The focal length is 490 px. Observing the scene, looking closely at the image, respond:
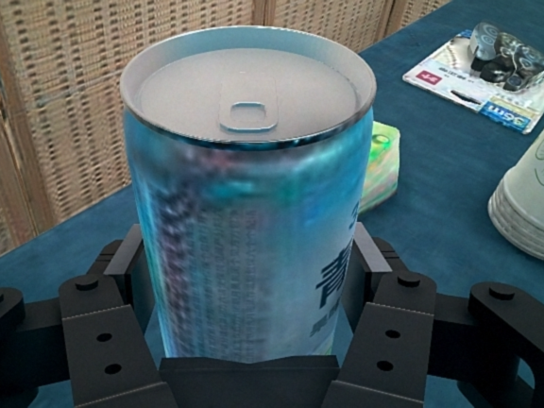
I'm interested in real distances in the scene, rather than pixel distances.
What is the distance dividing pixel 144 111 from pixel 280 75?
33 mm

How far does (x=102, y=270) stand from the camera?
126 mm

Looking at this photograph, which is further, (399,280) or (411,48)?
(411,48)

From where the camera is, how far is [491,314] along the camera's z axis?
0.328 ft

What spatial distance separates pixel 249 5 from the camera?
2.770ft

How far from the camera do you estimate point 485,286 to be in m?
0.109

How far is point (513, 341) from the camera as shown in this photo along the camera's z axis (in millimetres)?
94

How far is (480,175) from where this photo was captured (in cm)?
37.7

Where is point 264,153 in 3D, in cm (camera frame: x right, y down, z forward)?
(-0.1, -0.9, 8.6)

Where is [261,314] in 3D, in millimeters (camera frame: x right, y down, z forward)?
(-3, 25, 113)

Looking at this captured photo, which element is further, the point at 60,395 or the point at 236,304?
the point at 60,395

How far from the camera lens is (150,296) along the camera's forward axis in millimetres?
139

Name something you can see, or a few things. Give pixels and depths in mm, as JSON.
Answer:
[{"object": "white paper cups", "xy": [522, 223], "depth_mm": 316}, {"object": "drink can", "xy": [223, 274], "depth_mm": 104}]

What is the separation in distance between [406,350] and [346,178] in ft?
0.115

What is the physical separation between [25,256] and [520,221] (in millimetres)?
298

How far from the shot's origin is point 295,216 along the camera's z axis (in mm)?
95

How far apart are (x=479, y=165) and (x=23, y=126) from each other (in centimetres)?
52.6

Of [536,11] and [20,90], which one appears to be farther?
[536,11]
